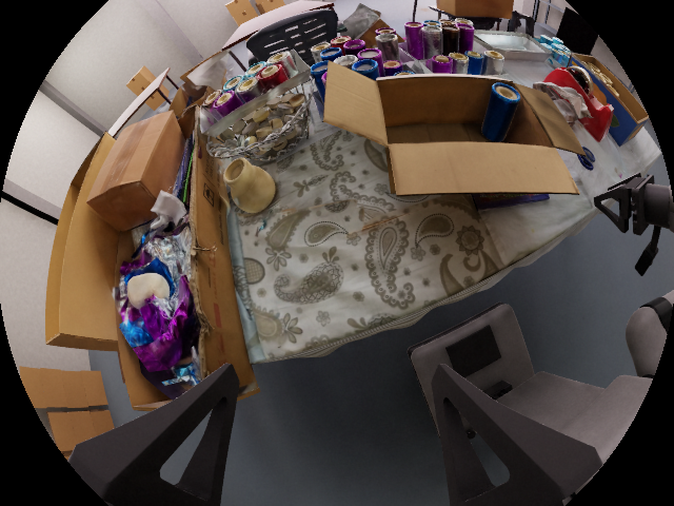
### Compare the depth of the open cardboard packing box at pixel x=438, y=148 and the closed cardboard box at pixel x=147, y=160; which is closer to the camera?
open cardboard packing box

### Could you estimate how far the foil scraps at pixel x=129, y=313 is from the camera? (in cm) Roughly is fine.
32

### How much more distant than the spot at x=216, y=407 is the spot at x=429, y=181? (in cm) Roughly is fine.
15

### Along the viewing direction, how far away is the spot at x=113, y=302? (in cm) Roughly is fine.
32

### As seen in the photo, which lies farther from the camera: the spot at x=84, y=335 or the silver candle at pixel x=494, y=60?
silver candle at pixel x=494, y=60

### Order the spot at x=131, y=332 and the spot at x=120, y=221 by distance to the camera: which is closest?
spot at x=131, y=332

